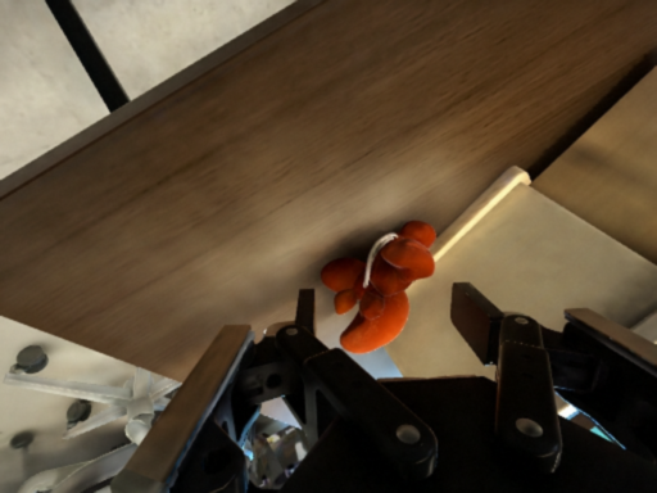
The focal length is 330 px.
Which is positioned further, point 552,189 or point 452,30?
point 552,189

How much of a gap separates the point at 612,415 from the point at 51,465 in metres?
1.947

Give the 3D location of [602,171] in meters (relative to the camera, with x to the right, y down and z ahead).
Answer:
(0.153, -0.042, 0.187)

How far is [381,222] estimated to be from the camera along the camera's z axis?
18.7cm

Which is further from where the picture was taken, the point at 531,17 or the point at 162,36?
the point at 162,36

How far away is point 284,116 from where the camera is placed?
0.123m

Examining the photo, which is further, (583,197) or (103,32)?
(103,32)

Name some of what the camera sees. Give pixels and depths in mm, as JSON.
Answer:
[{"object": "plush toy", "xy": [394, 256], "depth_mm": 152}]

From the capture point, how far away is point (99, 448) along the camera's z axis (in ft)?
4.707

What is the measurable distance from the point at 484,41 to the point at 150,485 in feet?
0.593

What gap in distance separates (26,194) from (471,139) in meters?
0.188

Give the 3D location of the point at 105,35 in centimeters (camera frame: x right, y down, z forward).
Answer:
(-41.5, -39.3, 62.1)

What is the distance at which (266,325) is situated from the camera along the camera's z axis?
202 millimetres

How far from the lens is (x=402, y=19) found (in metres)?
0.119

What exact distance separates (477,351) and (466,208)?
0.341ft

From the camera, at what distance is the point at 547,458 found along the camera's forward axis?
0.064m

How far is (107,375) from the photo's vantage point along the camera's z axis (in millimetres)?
1178

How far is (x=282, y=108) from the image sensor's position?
121 millimetres
